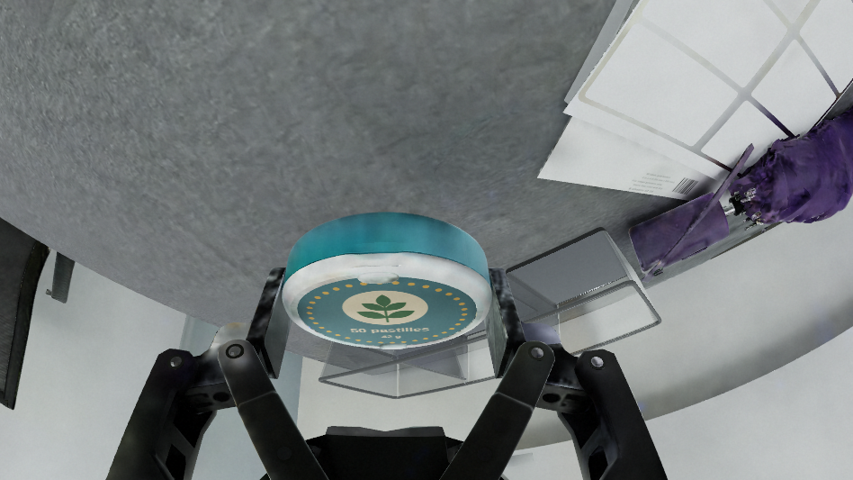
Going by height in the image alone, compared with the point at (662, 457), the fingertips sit higher.
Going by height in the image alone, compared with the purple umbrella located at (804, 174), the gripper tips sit lower.
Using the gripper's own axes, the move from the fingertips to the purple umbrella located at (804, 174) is 0.28m right, 0.03m up and 0.03m forward.
